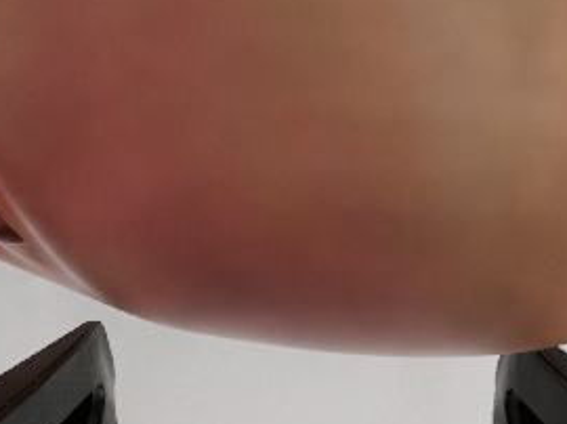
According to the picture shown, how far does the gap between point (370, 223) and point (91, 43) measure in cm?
2.8

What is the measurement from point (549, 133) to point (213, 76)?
2.6 centimetres

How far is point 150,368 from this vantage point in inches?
7.18

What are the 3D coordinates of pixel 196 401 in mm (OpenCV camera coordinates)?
(-32, 68, 184)

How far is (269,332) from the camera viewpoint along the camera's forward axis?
0.067 m

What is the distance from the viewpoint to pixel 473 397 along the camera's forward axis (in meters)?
0.180

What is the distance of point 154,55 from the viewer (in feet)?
0.131

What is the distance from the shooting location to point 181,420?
0.185m

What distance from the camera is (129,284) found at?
0.062 m

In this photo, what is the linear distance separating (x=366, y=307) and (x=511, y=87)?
1.11 inches

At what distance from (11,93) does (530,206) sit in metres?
0.049

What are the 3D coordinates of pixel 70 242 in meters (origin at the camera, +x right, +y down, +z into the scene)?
(-0.024, 0.004, 0.058)

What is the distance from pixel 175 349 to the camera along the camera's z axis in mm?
181

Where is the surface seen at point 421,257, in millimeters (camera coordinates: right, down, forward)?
(12, 4, 48)

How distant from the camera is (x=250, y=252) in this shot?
52 millimetres

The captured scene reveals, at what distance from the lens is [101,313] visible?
180 mm
